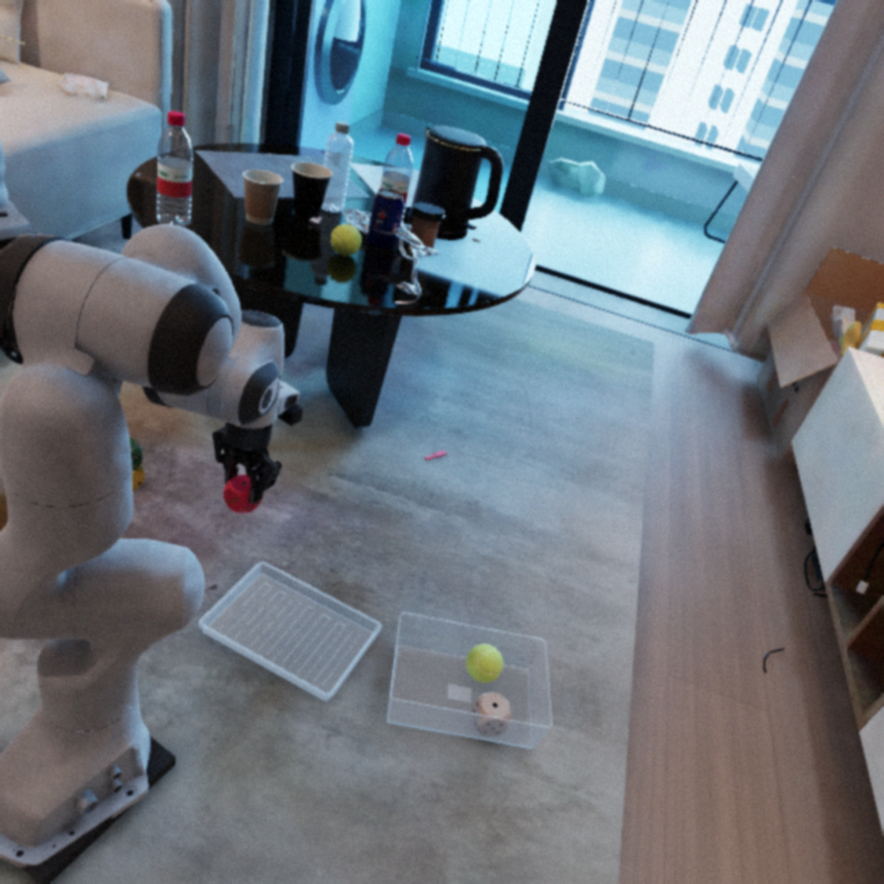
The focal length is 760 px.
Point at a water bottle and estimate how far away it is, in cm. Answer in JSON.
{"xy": [173, 169], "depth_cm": 141.1}
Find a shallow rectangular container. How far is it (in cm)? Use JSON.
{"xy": [270, 627], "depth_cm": 127.7}
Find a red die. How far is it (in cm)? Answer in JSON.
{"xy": [238, 496], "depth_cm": 128.6}
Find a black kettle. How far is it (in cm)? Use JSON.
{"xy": [445, 178], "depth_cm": 167.3}
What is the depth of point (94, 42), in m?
2.081
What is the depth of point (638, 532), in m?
1.718
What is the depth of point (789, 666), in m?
1.493
